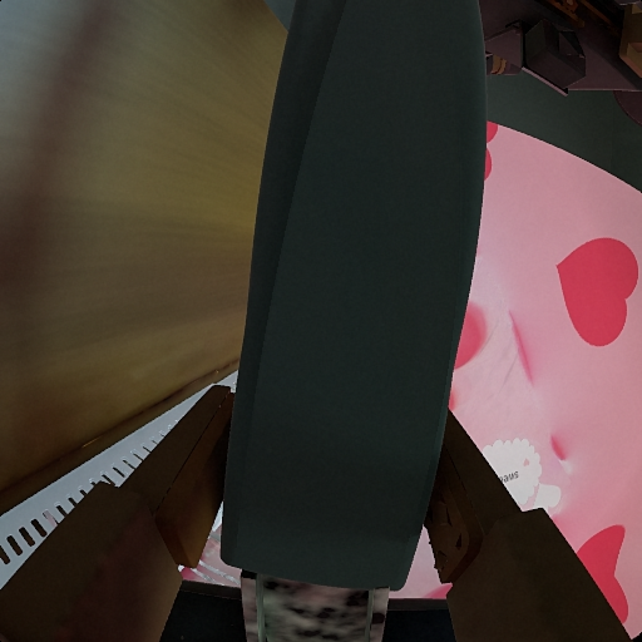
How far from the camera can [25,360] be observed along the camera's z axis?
100mm

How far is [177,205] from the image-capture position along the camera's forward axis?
0.174 m

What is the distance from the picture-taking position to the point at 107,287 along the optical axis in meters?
0.143

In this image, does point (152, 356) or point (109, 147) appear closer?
point (109, 147)

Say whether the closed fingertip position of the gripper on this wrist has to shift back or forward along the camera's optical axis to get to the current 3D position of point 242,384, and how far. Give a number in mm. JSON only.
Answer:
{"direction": "back", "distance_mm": 23}

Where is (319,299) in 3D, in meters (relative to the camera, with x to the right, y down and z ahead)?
(0.000, -0.002, 0.034)

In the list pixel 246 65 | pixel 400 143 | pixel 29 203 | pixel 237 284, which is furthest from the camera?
pixel 237 284

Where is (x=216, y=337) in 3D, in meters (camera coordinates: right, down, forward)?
(-0.095, 0.015, 0.271)

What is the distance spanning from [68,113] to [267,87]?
17.2 cm

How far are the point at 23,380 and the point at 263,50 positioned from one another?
0.271 m

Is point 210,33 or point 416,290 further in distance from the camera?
point 210,33

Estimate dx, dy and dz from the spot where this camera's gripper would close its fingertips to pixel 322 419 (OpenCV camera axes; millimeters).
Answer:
(-1, -10, -27)

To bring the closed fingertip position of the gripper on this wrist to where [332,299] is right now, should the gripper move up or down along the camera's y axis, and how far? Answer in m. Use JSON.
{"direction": "up", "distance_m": 0.024}

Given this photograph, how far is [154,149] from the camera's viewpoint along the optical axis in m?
0.139

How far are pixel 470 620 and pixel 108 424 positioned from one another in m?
0.215

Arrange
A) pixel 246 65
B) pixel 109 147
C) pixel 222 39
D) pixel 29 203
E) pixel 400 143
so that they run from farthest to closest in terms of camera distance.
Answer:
pixel 246 65, pixel 222 39, pixel 109 147, pixel 29 203, pixel 400 143

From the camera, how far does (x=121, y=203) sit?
0.436ft

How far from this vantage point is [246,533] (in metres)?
0.040

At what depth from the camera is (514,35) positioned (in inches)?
3.79

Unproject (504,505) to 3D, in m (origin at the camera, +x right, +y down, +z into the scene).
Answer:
(0.025, 0.025, 0.032)

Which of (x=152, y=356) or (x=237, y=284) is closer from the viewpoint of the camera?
(x=152, y=356)

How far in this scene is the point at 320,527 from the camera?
0.039m

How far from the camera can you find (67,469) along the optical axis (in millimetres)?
131

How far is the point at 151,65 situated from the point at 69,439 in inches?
8.41

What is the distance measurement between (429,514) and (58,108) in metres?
0.179

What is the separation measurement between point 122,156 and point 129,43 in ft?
0.202

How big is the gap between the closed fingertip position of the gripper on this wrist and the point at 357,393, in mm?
31
